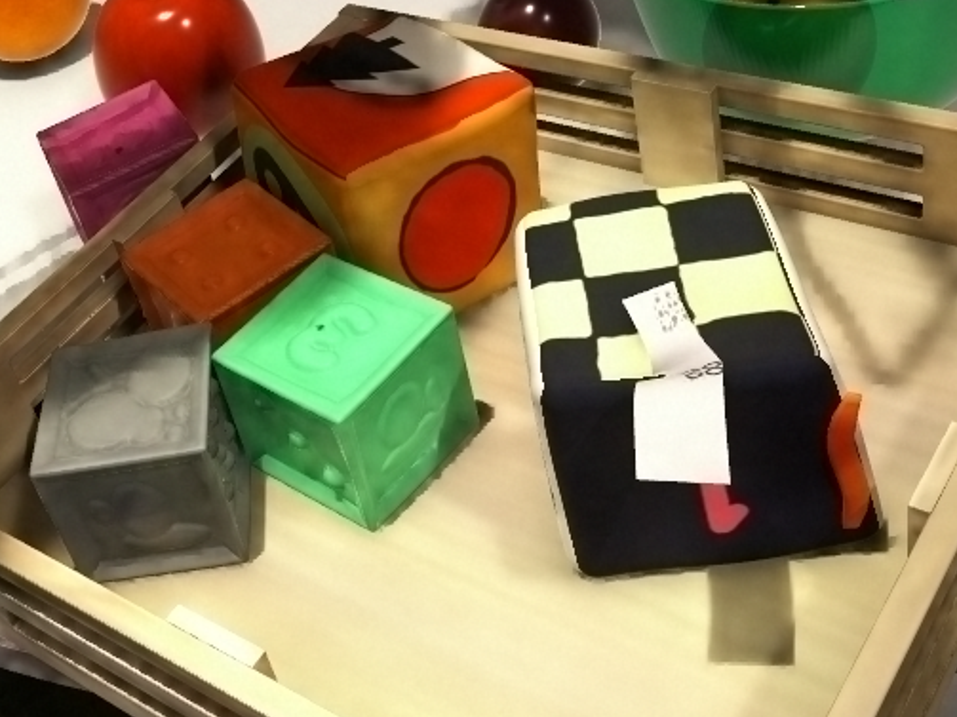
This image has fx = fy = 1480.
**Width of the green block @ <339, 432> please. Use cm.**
7.5 centimetres

